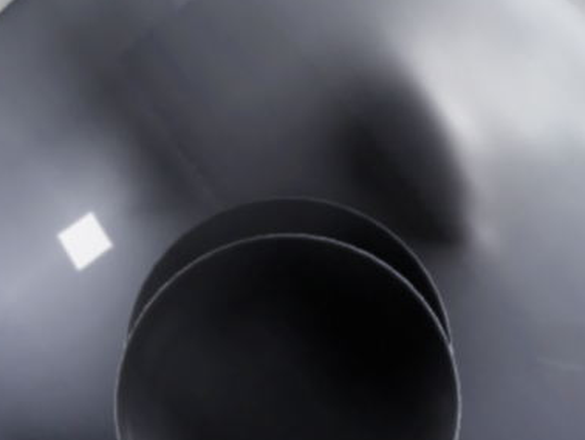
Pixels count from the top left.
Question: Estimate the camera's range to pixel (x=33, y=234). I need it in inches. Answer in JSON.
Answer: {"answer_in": 6.2}

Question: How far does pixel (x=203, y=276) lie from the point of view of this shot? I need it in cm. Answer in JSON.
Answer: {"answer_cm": 12.2}

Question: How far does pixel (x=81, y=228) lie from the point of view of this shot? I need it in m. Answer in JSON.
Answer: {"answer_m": 0.156}

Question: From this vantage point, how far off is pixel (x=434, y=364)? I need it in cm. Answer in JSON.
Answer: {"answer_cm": 12.1}

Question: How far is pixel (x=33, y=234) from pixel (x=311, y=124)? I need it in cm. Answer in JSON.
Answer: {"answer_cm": 5.9}

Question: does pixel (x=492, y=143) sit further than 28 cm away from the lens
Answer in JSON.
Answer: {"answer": false}

